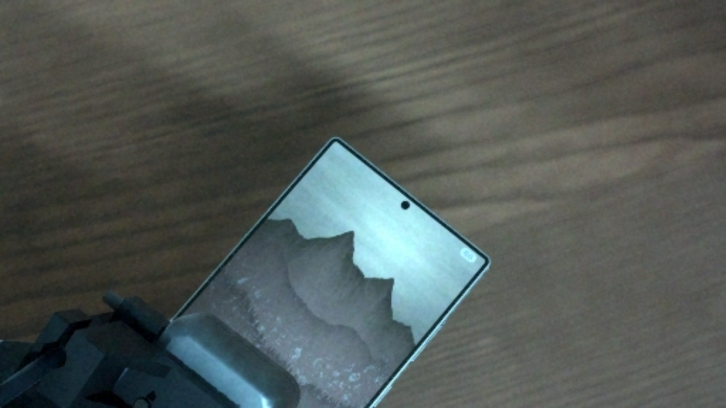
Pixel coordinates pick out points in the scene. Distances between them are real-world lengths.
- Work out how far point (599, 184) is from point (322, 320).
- 20.9 cm
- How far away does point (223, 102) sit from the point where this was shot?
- 64.0 cm
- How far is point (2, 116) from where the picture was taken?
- 63.9 cm
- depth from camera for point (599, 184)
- 62.9 cm
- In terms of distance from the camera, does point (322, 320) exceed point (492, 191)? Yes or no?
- No
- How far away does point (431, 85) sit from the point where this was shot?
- 64.2 cm
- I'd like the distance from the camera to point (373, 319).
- 47.5 cm
